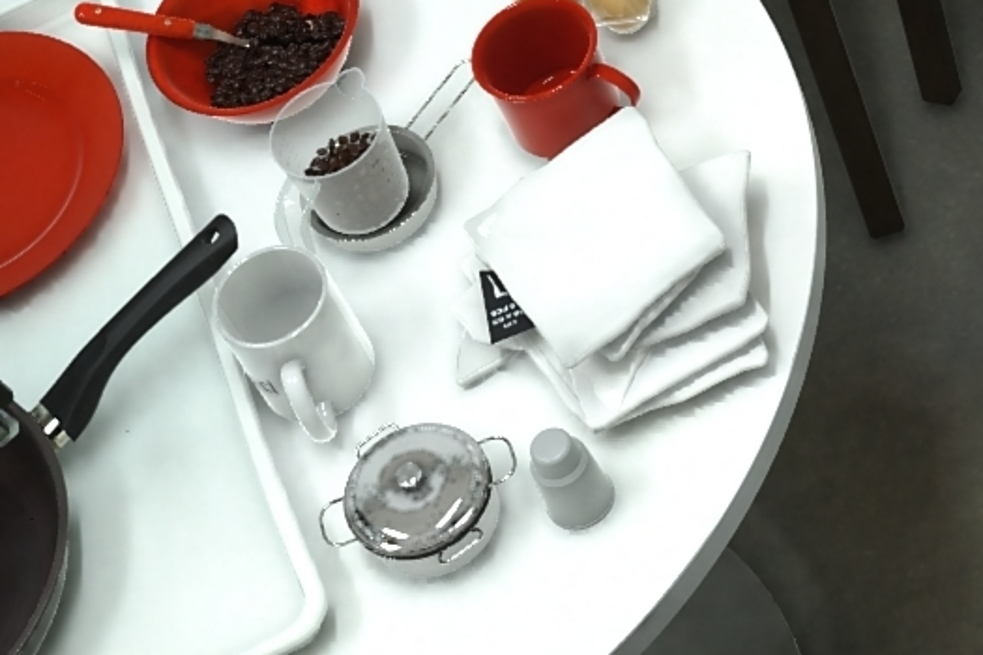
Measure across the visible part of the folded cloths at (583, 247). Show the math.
Real size ≈ 13.8 cm
Endpoints: (514, 299), (681, 174)
Apparent size = sqrt((681 - 514)^2 + (299 - 174)^2) = 209 px
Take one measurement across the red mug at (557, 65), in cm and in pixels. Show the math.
Real size ≈ 8.6 cm
Endpoints: (496, 106), (597, 40)
Apparent size = sqrt((597 - 496)^2 + (106 - 40)^2) = 121 px
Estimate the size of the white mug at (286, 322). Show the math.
Real size ≈ 12.5 cm
Endpoints: (243, 257), (345, 409)
Apparent size = sqrt((345 - 243)^2 + (409 - 257)^2) = 183 px
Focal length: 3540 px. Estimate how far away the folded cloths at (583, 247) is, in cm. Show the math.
Depth = focal length * real size / apparent size = 3540 * 13.8 / 209 = 233.7 cm
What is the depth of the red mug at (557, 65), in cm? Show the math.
Depth = focal length * real size / apparent size = 3540 * 8.6 / 121 = 251.6 cm
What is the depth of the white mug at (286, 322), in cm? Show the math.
Depth = focal length * real size / apparent size = 3540 * 12.5 / 183 = 241.8 cm
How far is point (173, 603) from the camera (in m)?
2.36
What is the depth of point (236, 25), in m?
2.61
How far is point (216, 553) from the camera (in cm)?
236.8
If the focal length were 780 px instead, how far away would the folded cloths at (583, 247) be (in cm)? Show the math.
Depth = focal length * real size / apparent size = 780 * 13.8 / 209 = 51.5 cm
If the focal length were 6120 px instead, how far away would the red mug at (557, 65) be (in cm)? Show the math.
Depth = focal length * real size / apparent size = 6120 * 8.6 / 121 = 435.0 cm
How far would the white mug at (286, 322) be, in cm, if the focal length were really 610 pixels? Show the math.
Depth = focal length * real size / apparent size = 610 * 12.5 / 183 = 41.7 cm
